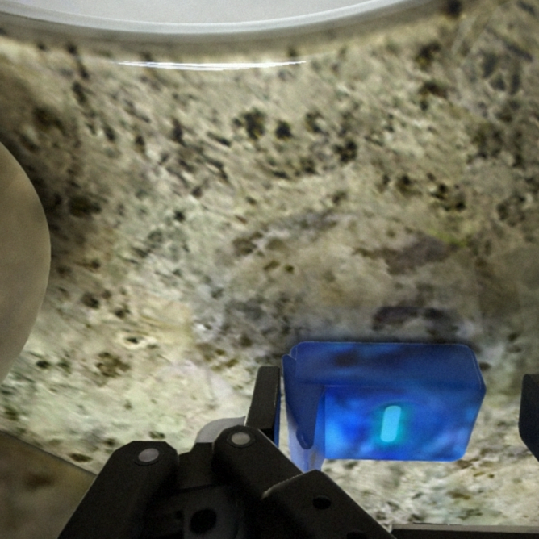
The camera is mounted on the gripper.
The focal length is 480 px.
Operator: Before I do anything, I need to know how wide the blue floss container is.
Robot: The breadth of the blue floss container is about 6.0cm.
